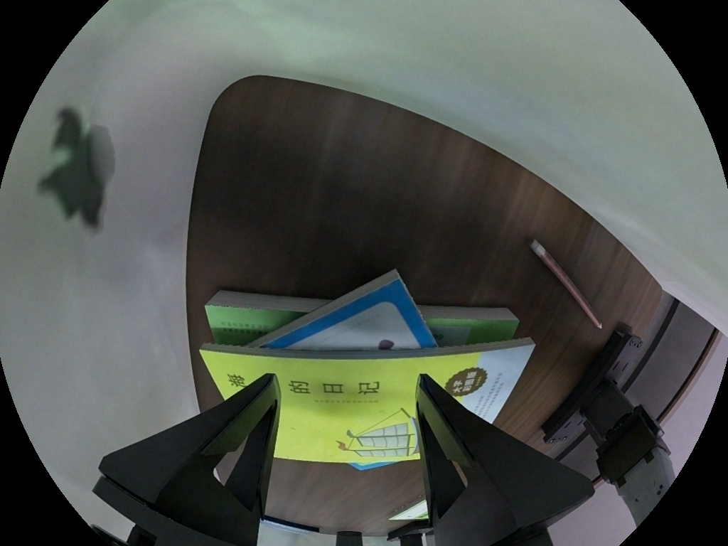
(1) Does the blue landscape box at column 281, row 522 lie farther from the camera than the blue book at column 340, row 325? Reply YES or NO.
Solution: YES.
(2) Does the spot at pixel column 138, row 400 lie farther from the camera than the spot at pixel column 173, row 276? Reply YES or NO.
Solution: NO.
(3) Does the spot at pixel column 283, row 267 lie farther from the camera than the spot at pixel column 103, row 346? Reply YES or NO.
Solution: YES.
(4) Does the spot at pixel column 309, row 439 lie farther from the camera than the spot at pixel column 431, row 205? Reply YES or NO.
Solution: YES.
(5) Does the spot at pixel column 430, row 363 lie farther from the camera than the pink pencil at column 567, row 282? Reply YES or NO.
Solution: NO.
